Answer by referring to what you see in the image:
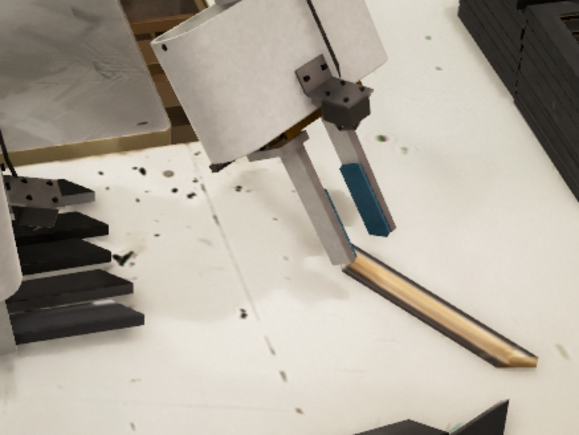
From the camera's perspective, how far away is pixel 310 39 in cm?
112.7

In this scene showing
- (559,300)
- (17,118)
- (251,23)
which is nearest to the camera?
(251,23)

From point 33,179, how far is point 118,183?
0.661ft

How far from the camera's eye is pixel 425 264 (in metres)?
1.20

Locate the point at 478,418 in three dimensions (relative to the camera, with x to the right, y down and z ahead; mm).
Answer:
(118, 125, 1066)

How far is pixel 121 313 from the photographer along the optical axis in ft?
3.65

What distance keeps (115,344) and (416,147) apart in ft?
1.01

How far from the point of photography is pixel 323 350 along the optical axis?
1125 millimetres

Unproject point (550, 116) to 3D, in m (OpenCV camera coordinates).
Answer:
(0.196, -0.076, 1.287)

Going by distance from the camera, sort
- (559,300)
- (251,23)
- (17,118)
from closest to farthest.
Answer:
(251,23), (559,300), (17,118)

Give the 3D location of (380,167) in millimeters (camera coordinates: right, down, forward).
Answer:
(68, -37, 1276)

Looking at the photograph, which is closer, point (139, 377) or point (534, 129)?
point (139, 377)

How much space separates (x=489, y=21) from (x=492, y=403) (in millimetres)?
397

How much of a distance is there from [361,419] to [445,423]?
0.177ft

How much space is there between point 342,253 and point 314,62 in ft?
0.43

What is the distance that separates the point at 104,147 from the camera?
4.188 ft

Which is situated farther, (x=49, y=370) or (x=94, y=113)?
(x=94, y=113)

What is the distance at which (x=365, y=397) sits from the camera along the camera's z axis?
3.594 ft

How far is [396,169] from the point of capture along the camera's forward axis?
1276 millimetres

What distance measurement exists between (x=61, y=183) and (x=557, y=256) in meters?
0.35

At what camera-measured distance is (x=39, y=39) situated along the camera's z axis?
1.37 metres

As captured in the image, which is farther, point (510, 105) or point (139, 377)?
point (510, 105)

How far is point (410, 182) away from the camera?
1.26m
